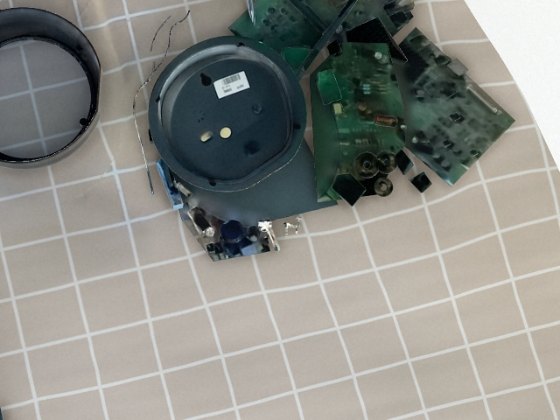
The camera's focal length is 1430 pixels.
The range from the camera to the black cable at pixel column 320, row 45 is 4.0 ft.
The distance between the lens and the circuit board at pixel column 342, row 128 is 3.9 ft.
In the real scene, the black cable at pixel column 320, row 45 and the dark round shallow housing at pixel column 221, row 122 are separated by 0.4 ft, point to point.
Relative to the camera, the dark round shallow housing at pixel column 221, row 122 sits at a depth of 3.9 ft.
